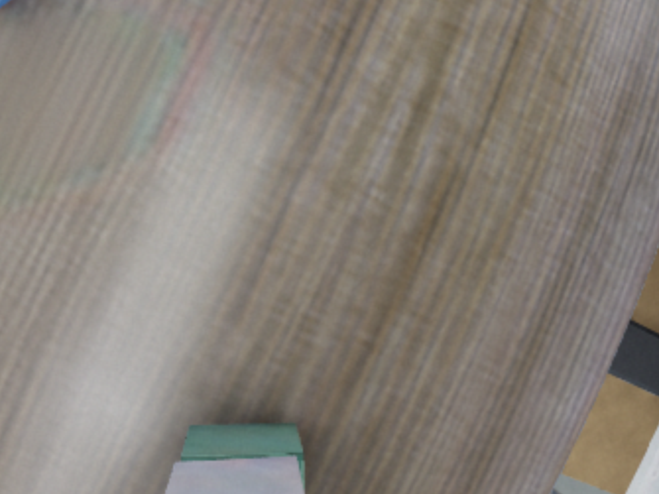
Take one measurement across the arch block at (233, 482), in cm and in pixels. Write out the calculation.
True size ≈ 2.9 cm
Edges: (167, 487), (300, 478)
Size in the image = √((300 - 167)² + (487 - 478)²) = 133 px
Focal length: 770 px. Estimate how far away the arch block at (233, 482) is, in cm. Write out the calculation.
Depth = focal length × true size / size in the image = 770 × 2.9 / 133 = 16.8 cm
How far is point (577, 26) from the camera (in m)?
0.21
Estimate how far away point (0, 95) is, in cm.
20.9
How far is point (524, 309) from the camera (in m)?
0.21
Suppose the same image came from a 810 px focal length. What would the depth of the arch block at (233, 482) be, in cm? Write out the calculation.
Depth = focal length × true size / size in the image = 810 × 2.9 / 133 = 17.7 cm
